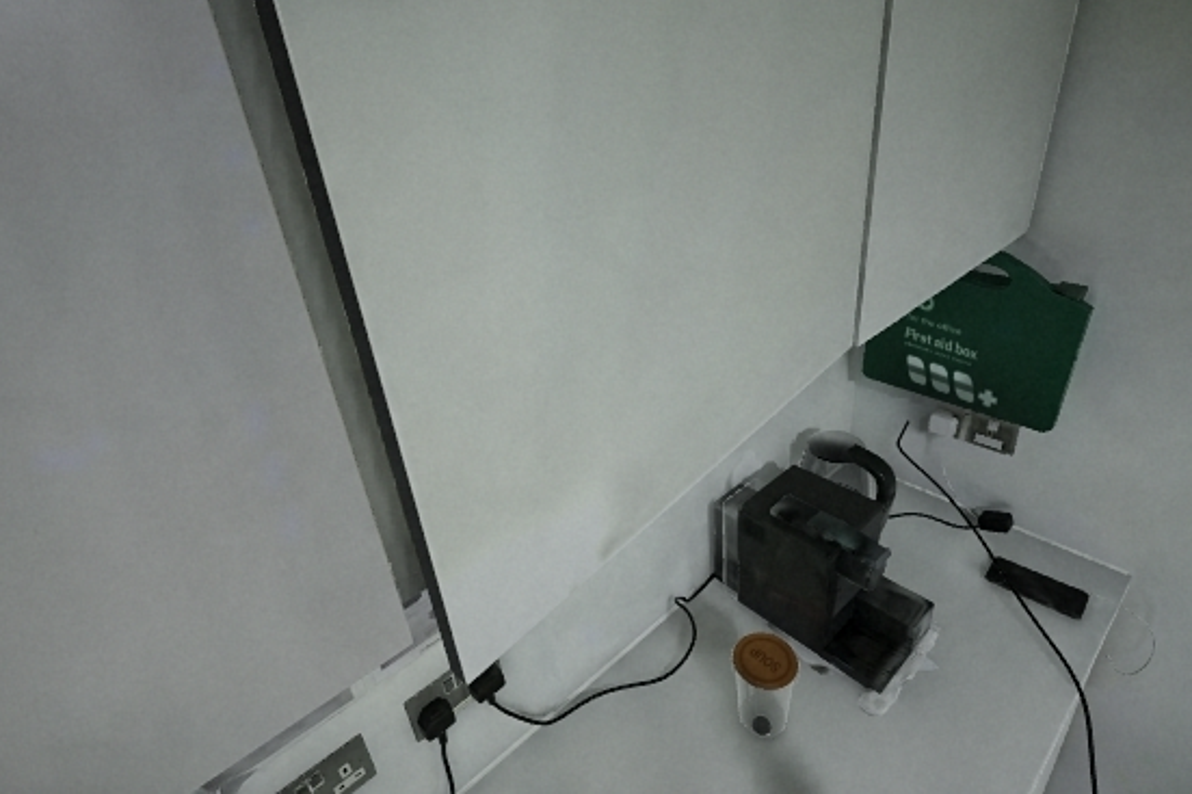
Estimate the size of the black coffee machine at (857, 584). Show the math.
Physical size ~ 38.6 cm
Edge pixels: (739, 505), (927, 632)
Size in the image = sqrt((927 - 739)**2 + (632 - 505)**2) = 227 px
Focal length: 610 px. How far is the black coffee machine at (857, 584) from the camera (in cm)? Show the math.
Distance from the camera = focal length * physical size / size in the image = 610 * 38.6 / 227 = 103.7 cm
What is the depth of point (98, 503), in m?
0.282
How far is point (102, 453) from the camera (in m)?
0.278
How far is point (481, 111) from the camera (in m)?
0.296
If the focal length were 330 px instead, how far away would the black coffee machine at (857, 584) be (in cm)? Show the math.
Distance from the camera = focal length * physical size / size in the image = 330 * 38.6 / 227 = 56.1 cm
